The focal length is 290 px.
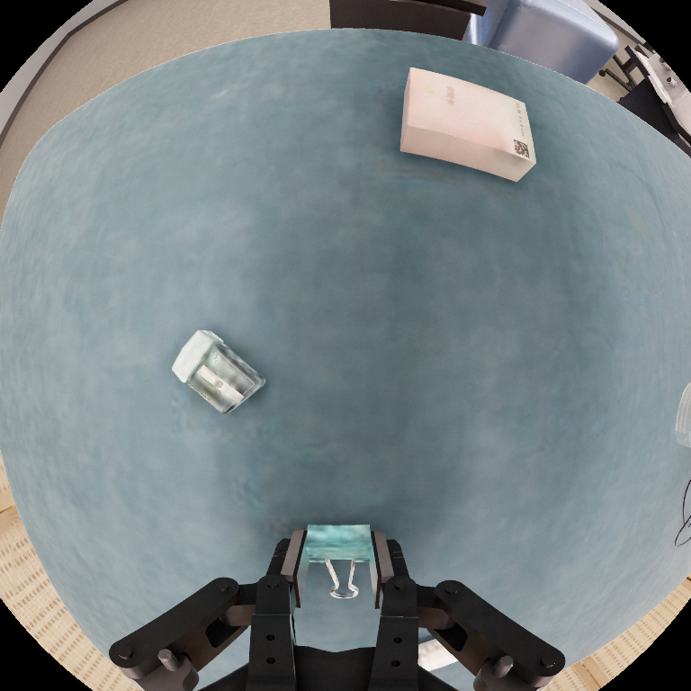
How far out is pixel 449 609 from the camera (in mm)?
68

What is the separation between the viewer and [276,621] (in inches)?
2.36

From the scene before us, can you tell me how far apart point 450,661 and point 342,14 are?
1.839 feet

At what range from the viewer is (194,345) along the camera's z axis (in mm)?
120

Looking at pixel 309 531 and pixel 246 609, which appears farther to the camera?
pixel 309 531

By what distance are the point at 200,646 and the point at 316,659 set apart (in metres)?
0.042

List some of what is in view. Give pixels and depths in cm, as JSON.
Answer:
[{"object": "small pencil sharpener", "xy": [224, 390], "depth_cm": 12.1}, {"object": "binder clip", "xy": [336, 548], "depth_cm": 11.6}, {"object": "small pale pink box", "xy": [435, 131], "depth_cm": 11.2}]

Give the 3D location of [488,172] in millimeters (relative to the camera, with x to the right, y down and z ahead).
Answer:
(81, -98, 134)

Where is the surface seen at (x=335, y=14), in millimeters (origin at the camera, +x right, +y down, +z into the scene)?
(-10, -335, 161)

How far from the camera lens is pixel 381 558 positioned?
102 mm

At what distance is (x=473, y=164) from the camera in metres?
0.130

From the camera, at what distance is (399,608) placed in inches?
2.77

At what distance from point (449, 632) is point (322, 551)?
0.072 m

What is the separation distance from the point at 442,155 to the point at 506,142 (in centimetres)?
3.6

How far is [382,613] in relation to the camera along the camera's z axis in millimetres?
69

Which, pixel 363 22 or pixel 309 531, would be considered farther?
pixel 363 22

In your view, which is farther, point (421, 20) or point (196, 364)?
point (421, 20)

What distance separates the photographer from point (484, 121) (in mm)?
111
